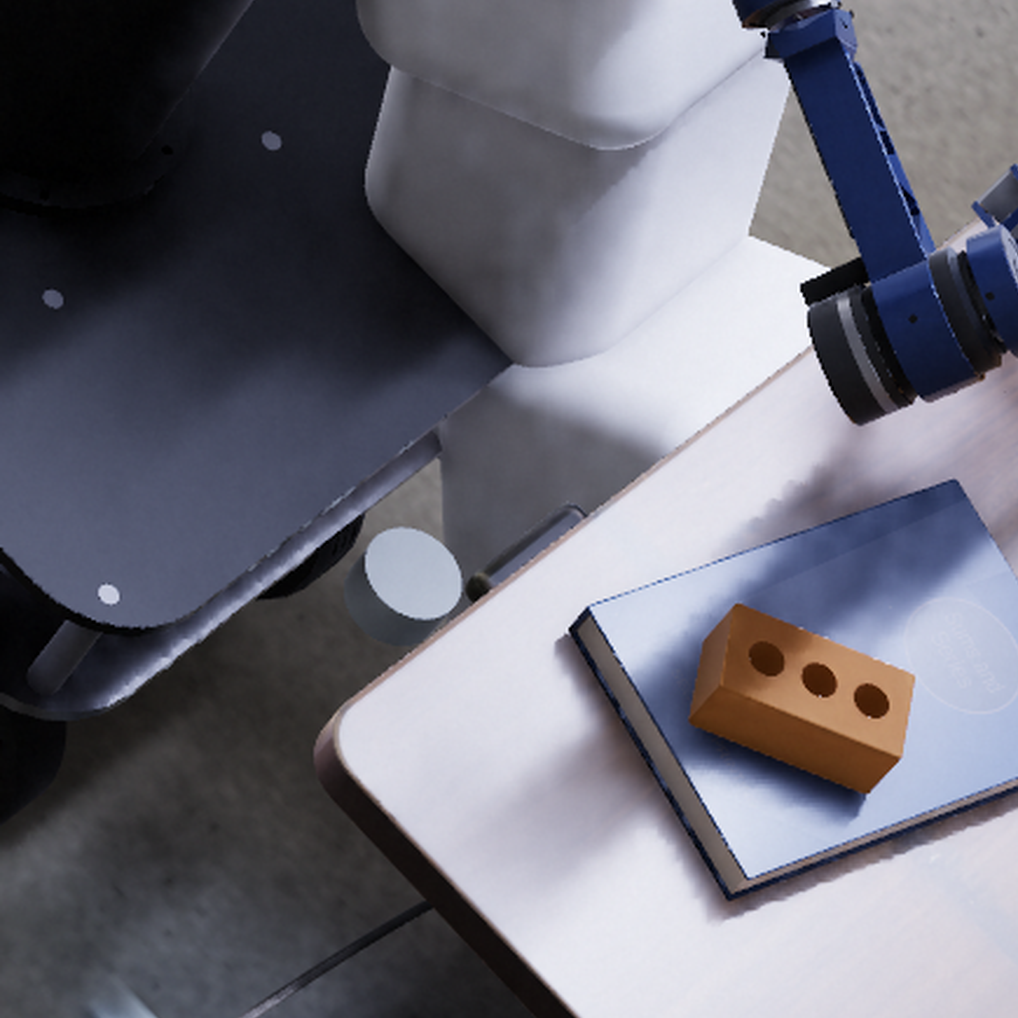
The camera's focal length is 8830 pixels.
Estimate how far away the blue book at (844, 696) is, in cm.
451.1
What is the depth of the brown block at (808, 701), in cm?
435.5
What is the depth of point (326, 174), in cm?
507.6
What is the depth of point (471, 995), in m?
5.305
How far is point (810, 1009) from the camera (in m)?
4.310
